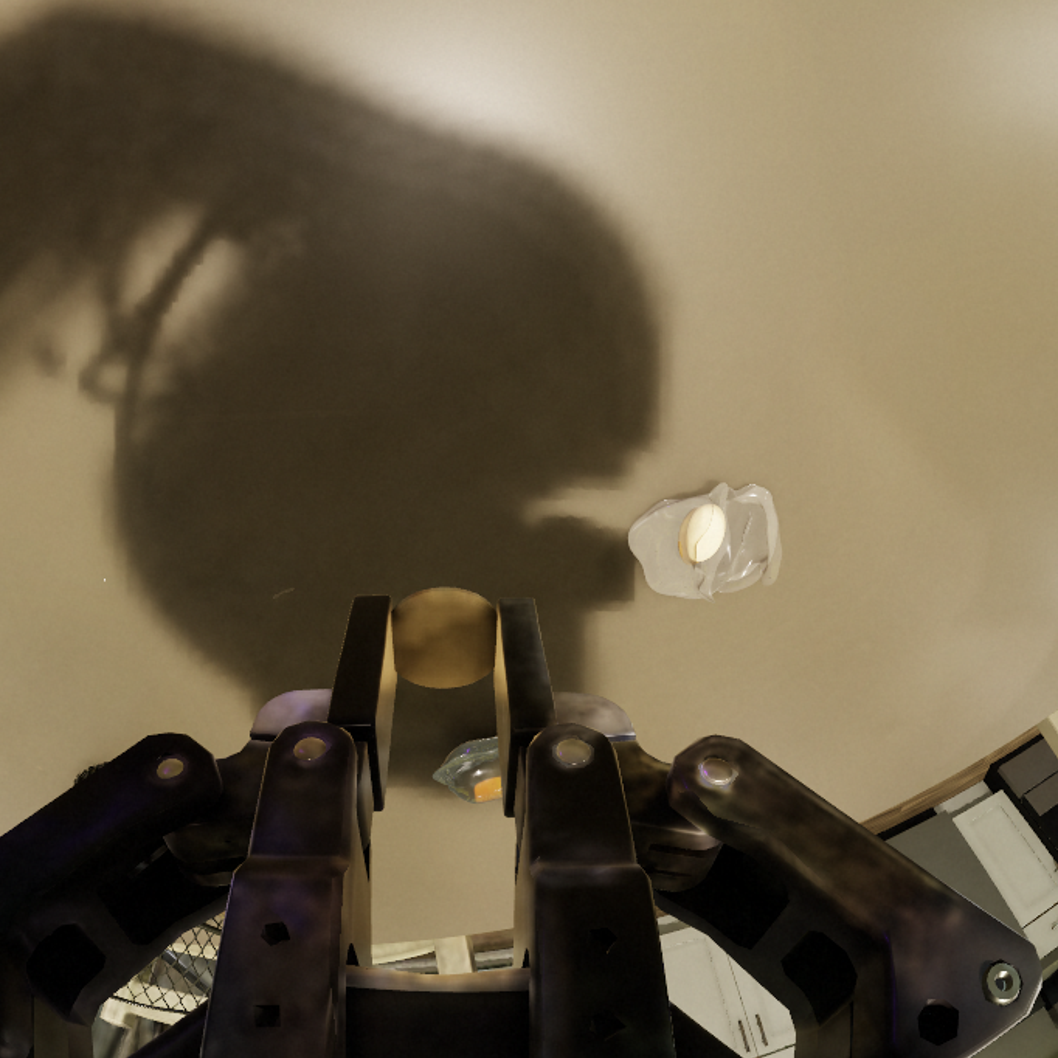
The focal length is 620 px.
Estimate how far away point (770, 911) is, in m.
0.065
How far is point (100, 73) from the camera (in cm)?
17.1
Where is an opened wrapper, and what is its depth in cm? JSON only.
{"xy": [674, 522], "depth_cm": 22.6}
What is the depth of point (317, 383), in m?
0.220
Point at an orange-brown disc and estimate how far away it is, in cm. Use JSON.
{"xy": [452, 633], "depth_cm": 11.6}
